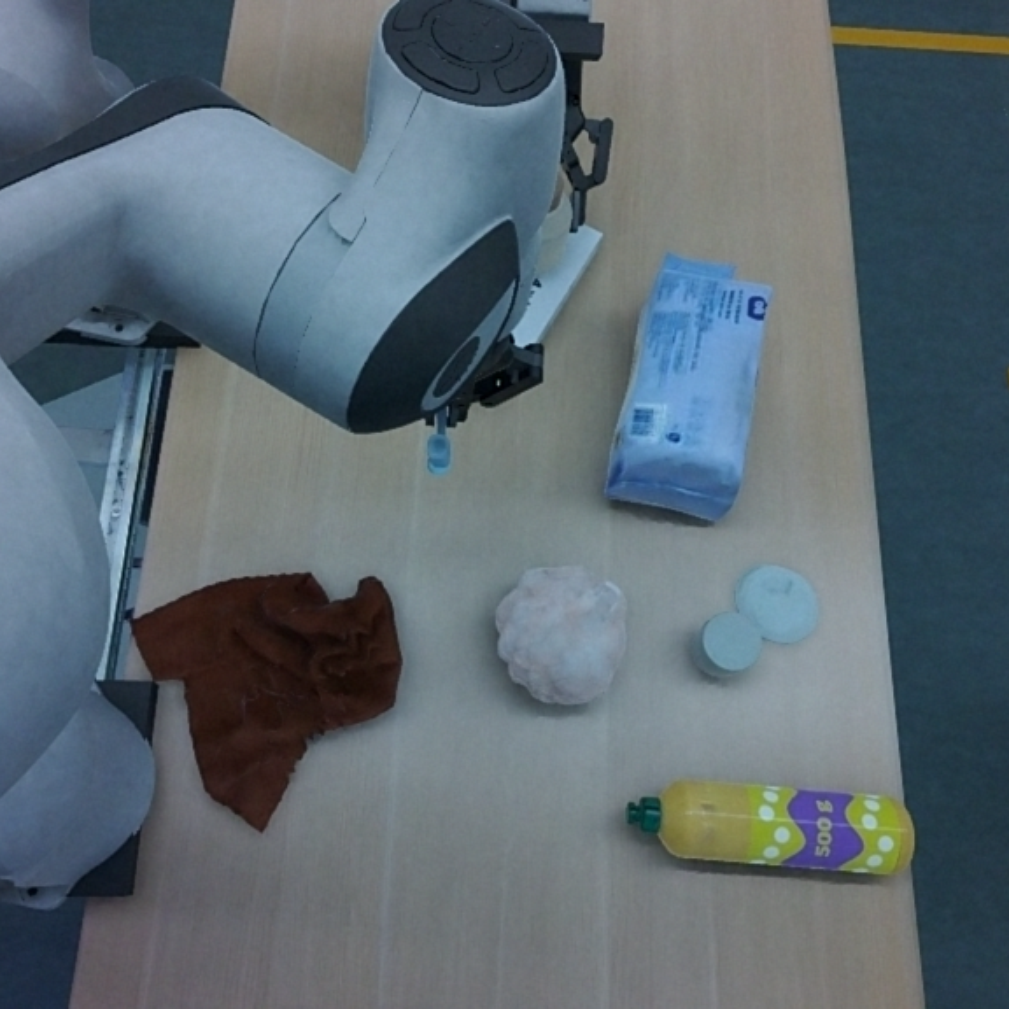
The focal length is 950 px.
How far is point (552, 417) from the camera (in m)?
0.945
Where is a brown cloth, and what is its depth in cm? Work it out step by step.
Pixel: (258, 678)
Edge pixels: (189, 729), (397, 631)
Size in pixels = sqrt((397 - 189)**2 + (729 - 631)**2) = 230 px
True size ~ 19.6 cm
Distance = focal length * true size / size in pixels = 950 * 19.6 / 230 = 81.0 cm
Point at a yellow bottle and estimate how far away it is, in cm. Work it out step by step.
Pixel: (738, 811)
Edge pixels: (660, 816), (914, 837)
Size in pixels = sqrt((914 - 660)**2 + (837 - 816)**2) = 255 px
True size ~ 20.8 cm
Distance = focal length * true size / size in pixels = 950 * 20.8 / 255 = 77.5 cm
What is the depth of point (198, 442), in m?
0.907
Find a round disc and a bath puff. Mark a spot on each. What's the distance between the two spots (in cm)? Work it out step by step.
Round disc: pixel (778, 594), depth ~ 90.0 cm
Bath puff: pixel (587, 638), depth ~ 80.0 cm
Difference in the image plane ~ 19.1 cm
Depth difference = 90.0 - 80.0 = 10.0 cm
Straight-line distance = sqrt(difference in the image plane**2 + depth difference**2) = sqrt(19.1**2 + 10.0**2) = 21.6 cm
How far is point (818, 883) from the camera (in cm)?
82.2
